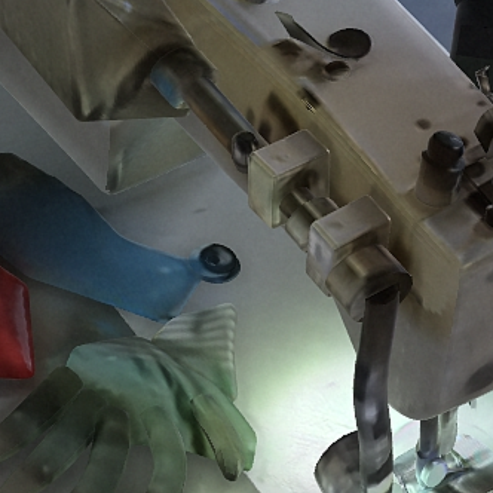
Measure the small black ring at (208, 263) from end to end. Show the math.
Actual size: about 2.9 cm
Endpoints: (190, 263), (240, 263)
Apparent size = 240 - 190 = 50 px
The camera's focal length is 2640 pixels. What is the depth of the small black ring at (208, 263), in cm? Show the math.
Depth = focal length * actual size / apparent size = 2640 * 2.9 / 50 = 153.1 cm
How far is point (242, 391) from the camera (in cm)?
144.5
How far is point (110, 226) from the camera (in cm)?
151.5
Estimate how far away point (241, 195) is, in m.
1.546
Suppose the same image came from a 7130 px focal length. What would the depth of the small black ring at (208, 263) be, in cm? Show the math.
Depth = focal length * actual size / apparent size = 7130 * 2.9 / 50 = 413.5 cm
